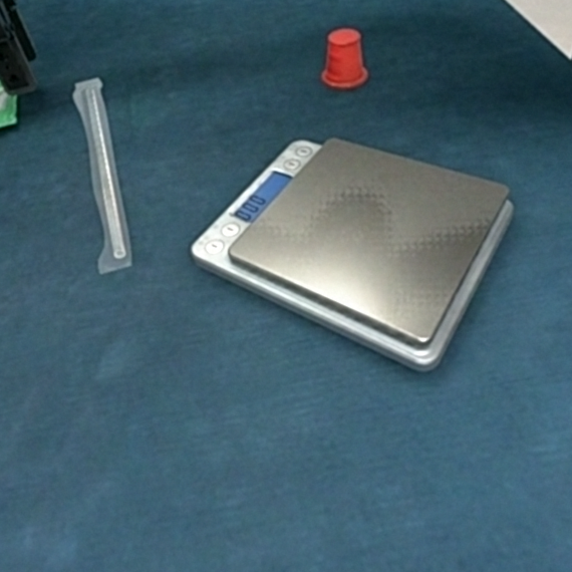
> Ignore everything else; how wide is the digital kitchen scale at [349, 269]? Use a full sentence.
Measured across, the digital kitchen scale at [349, 269] comes to 12.5 centimetres.
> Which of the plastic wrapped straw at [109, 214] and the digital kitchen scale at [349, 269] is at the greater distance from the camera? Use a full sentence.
Of the two, the plastic wrapped straw at [109, 214] and the digital kitchen scale at [349, 269], the farther is the plastic wrapped straw.
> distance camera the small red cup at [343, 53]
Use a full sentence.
The z-distance from the camera to the small red cup at [343, 53] is 33.6 centimetres.
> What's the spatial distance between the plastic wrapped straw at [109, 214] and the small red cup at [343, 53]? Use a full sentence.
distance from the plastic wrapped straw at [109, 214] to the small red cup at [343, 53] is roughly 18.5 centimetres
